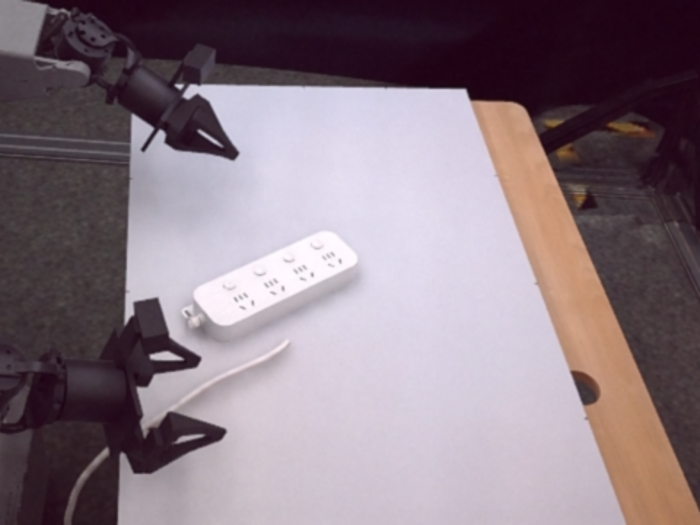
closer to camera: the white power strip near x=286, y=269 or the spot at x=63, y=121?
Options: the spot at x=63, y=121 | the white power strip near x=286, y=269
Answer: the white power strip near x=286, y=269
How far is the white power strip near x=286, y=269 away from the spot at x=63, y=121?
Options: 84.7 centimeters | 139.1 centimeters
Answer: 139.1 centimeters
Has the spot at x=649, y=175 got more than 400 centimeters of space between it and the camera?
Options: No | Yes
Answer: No
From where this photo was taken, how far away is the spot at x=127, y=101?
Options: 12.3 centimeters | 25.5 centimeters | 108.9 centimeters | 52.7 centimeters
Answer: 108.9 centimeters
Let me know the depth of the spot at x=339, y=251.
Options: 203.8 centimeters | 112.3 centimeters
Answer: 112.3 centimeters
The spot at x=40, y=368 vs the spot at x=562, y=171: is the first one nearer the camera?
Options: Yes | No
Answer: Yes
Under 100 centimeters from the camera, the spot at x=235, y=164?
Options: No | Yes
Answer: No
